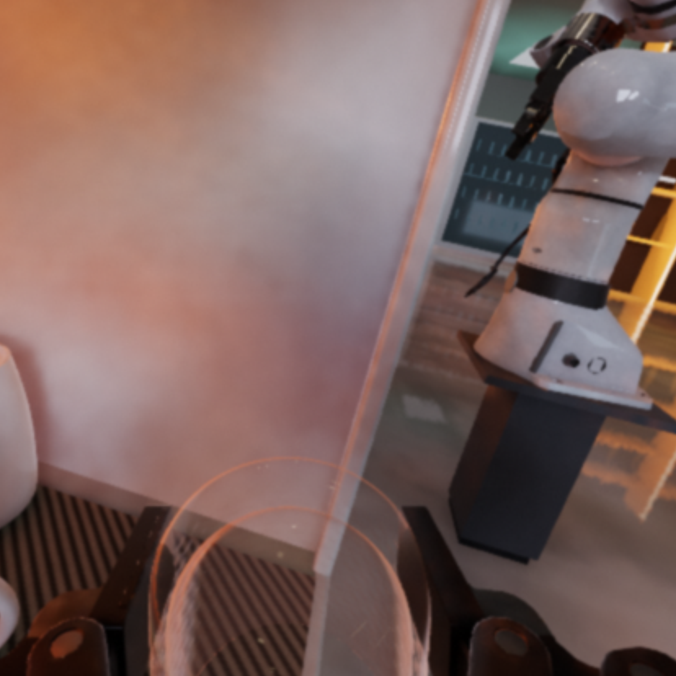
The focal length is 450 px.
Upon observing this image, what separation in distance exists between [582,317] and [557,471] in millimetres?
221

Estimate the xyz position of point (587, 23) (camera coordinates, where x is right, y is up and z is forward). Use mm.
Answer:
(386, 501, 744)

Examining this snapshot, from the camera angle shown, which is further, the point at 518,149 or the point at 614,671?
the point at 518,149

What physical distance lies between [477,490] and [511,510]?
5.4 cm

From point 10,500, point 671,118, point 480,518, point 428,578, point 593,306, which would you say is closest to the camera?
point 428,578

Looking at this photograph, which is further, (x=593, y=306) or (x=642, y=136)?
(x=593, y=306)

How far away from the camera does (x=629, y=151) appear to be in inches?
21.15

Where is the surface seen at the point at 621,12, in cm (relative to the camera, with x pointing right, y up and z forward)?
(43.3, 51.2, 73.9)

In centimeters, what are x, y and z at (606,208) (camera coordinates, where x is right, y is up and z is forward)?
(31.8, 16.1, 58.5)

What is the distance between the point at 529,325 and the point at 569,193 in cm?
17.4

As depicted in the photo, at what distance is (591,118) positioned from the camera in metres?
0.506

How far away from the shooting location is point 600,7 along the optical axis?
742 millimetres

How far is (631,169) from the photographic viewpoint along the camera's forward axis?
0.605 metres

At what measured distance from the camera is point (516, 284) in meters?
0.648

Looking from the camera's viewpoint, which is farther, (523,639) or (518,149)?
(518,149)

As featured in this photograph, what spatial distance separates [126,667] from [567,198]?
659mm

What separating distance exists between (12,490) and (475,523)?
651mm

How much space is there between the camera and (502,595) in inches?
3.96

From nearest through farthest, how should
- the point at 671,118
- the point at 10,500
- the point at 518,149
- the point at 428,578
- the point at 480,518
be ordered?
the point at 428,578
the point at 10,500
the point at 671,118
the point at 480,518
the point at 518,149

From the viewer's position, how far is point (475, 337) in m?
0.774

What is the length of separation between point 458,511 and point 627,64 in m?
0.628

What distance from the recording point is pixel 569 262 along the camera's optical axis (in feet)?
1.973

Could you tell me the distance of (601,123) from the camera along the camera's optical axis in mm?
505
